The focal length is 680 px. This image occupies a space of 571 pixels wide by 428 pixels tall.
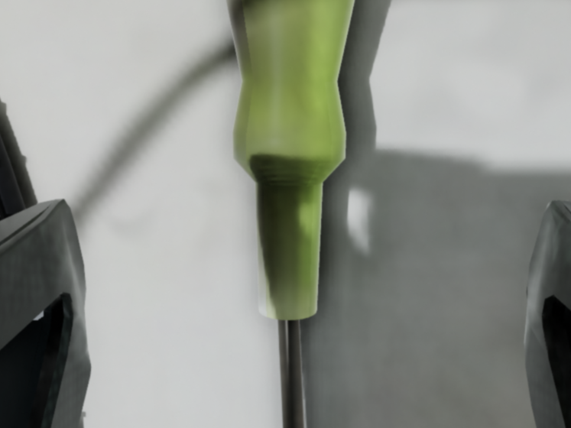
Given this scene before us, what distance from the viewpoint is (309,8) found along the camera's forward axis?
121mm

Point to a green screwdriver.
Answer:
(300, 71)

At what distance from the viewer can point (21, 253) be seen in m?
0.07

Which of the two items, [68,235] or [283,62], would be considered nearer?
[68,235]

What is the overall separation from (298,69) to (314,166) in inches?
0.73

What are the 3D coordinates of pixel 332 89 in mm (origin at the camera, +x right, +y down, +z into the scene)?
(9, -24, 130)

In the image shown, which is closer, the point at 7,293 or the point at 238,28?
the point at 7,293

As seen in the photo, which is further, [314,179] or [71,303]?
[314,179]

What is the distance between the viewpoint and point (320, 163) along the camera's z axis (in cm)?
12.8

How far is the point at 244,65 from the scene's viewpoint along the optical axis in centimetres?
12.9

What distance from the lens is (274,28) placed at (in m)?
0.12

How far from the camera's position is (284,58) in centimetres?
12.4

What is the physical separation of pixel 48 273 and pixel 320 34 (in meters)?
0.07

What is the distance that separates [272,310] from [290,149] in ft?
0.11

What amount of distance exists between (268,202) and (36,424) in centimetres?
6.9

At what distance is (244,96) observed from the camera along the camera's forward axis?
130 mm

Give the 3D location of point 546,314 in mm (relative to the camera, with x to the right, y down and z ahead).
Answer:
(30, 12, 78)

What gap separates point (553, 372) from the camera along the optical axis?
0.07 m
